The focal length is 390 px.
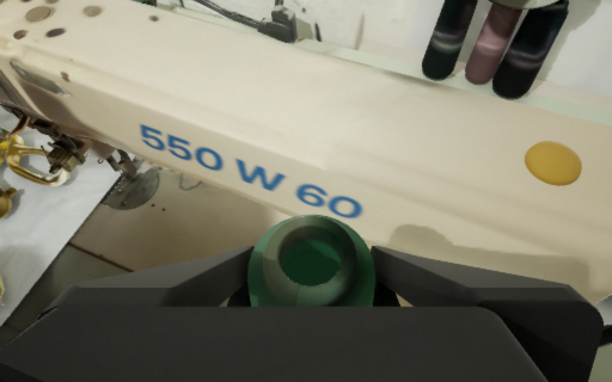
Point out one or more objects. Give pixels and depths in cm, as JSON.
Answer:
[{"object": "mauve thread spool", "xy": [499, 26], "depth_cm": 44.3}]

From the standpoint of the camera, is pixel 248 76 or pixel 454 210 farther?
pixel 248 76

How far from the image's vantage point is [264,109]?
0.21 m

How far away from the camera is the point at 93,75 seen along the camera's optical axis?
0.23 metres

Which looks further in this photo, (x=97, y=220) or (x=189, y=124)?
(x=97, y=220)

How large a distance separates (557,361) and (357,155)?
0.14 meters

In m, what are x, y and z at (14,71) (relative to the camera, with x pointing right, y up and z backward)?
(-0.189, 0.078, -0.255)

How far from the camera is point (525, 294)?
0.06 meters

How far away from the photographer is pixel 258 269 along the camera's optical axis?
0.12 m

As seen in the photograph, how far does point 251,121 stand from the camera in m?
0.21

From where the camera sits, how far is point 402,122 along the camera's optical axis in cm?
20.3

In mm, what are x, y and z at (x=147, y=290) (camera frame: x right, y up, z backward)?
(-25, -16, -62)

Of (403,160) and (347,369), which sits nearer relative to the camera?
(347,369)

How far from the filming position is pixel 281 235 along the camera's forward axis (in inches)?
4.48

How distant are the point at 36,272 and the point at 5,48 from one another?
0.789 ft

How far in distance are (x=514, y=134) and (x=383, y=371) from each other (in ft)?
0.60

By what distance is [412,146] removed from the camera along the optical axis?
0.19m

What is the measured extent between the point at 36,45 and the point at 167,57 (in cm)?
8.5
